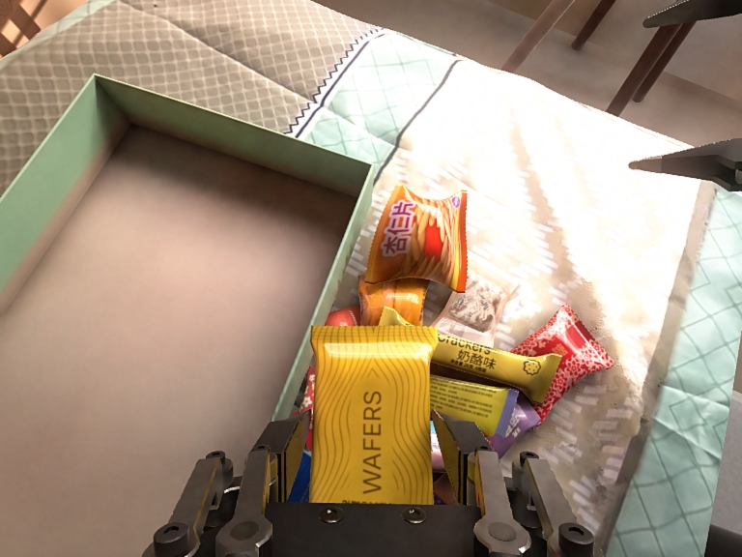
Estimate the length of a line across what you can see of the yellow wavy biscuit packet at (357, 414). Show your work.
Physical span ≈ 5.4 cm
Endpoints: (313, 414), (429, 414)
Span in pixels = 429 - 313 = 116 px
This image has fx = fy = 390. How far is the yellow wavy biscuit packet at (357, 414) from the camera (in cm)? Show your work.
Depth = focal length · physical span / span in pixels = 390 · 5.4 / 116 = 18.2 cm
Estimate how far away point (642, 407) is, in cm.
27.9
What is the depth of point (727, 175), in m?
0.16
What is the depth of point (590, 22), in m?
0.91
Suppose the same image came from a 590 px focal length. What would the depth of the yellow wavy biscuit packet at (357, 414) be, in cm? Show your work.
Depth = focal length · physical span / span in pixels = 590 · 5.4 / 116 = 27.5 cm
